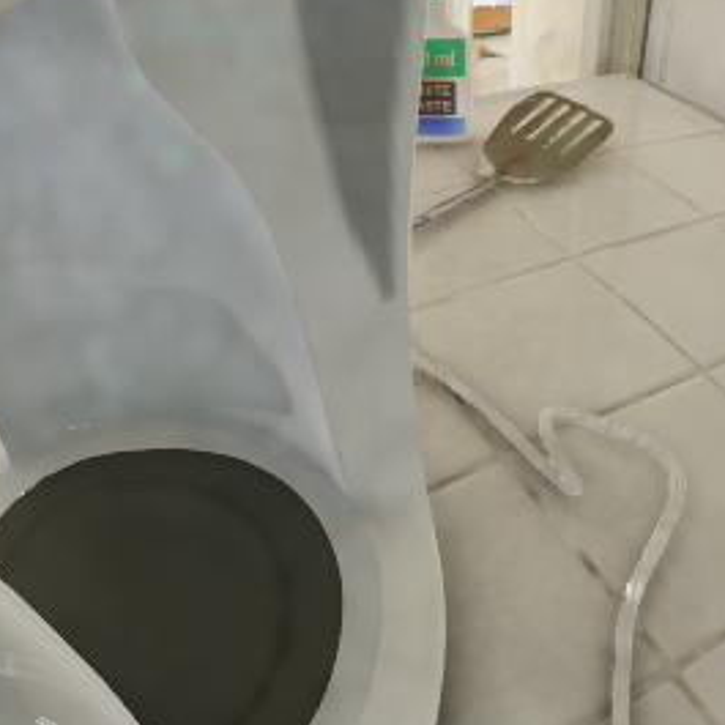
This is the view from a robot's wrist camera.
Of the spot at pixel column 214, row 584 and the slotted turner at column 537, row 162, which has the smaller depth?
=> the spot at pixel column 214, row 584
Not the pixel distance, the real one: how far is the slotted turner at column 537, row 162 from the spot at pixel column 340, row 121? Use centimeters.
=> about 37.1 centimeters
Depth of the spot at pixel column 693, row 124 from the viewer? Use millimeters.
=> about 535 millimeters
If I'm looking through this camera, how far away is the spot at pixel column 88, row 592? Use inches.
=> about 8.1 inches
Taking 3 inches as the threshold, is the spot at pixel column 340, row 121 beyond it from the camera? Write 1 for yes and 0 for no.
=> 1
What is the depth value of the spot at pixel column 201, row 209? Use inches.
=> about 7.2 inches
